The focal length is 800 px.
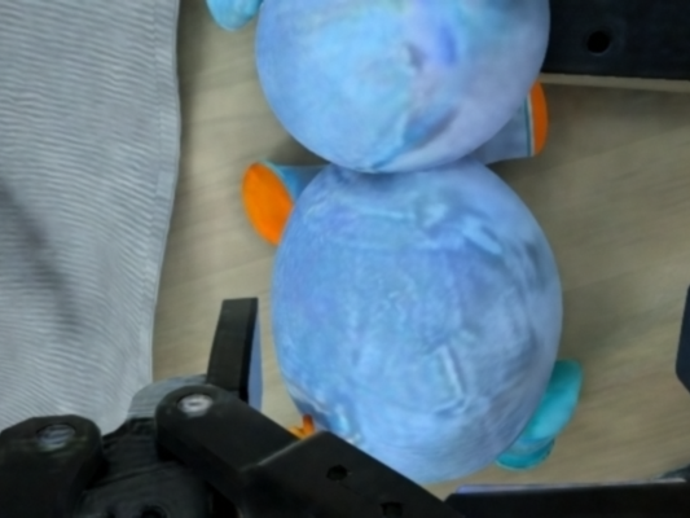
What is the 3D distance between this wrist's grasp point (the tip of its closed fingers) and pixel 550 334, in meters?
0.12

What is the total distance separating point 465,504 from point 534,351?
0.616 feet

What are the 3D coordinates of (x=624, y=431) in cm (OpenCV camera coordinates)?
(14.7, 9.1, 42.3)

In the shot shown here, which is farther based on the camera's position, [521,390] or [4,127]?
[4,127]

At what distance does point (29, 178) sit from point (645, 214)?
28.5 centimetres

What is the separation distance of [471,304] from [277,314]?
0.07m

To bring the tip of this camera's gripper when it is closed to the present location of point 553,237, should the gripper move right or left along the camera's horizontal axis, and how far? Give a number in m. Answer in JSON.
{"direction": "right", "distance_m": 0.074}

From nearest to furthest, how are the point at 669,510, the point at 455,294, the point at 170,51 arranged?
the point at 669,510
the point at 455,294
the point at 170,51

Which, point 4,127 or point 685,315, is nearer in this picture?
point 685,315

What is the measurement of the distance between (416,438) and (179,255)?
164 mm

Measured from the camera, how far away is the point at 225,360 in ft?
0.42

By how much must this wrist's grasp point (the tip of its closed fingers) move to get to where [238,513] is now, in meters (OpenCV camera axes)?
(-0.041, 0.028, -0.054)

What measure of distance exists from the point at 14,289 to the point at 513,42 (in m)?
0.24

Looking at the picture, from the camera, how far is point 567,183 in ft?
1.22

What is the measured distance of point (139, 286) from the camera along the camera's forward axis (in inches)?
14.07

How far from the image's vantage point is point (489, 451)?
0.30 m

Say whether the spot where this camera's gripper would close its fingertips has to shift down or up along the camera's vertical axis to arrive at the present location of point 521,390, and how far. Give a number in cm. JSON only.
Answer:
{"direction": "down", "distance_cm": 3.6}

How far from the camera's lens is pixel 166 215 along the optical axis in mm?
353

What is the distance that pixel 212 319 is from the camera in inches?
15.32

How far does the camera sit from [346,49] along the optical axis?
8.90 inches

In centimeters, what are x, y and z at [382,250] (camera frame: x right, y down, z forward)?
(1.2, -0.3, 25.3)

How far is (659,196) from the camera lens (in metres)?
0.38

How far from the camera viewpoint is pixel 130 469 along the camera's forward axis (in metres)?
0.11

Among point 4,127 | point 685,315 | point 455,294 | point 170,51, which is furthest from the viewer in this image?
point 4,127

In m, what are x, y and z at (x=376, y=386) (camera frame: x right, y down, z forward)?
(0.010, 0.041, 0.254)

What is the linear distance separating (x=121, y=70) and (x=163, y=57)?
24mm

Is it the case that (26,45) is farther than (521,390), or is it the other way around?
(26,45)
